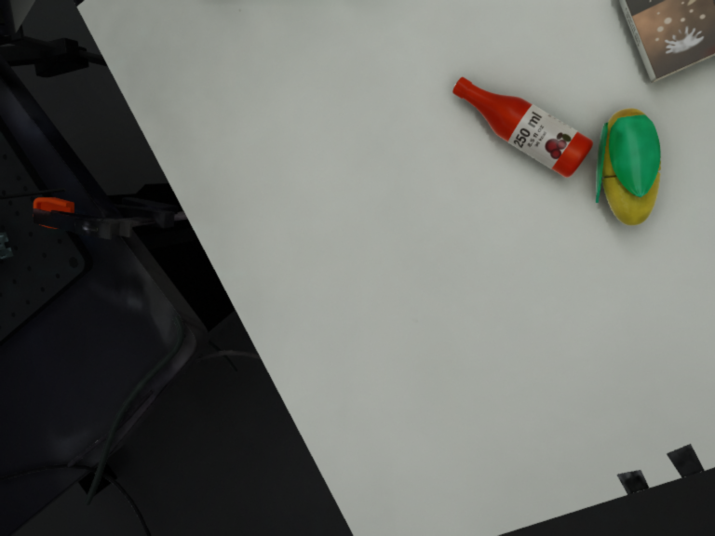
depth of the point at 48,438
Reply in plain English. Answer: About 0.656m.
Please tell me the depth of the red bottle at 557,140 as seen from the camera. Reply in plain English. Answer: The red bottle at 557,140 sits about 0.429m away.
the camera and the point at 710,512 more than 2.7m apart? Answer yes or no. Answer: no
Estimate how far the point at 710,512 lies from the red bottle at 557,140 in the physical scene. Reply in plain English. Answer: They're about 1.117m apart.
Which of the point at 119,127 and the point at 178,319 is the camera farther from? Reply in plain English. Answer: Farther: the point at 119,127
So how far away from us is the point at 119,60 in this picture? Reply in plain English. Answer: 0.562m, roughly.
Is the gap between the camera and the point at 81,261 smaller than 1m? Answer yes or no. Answer: yes
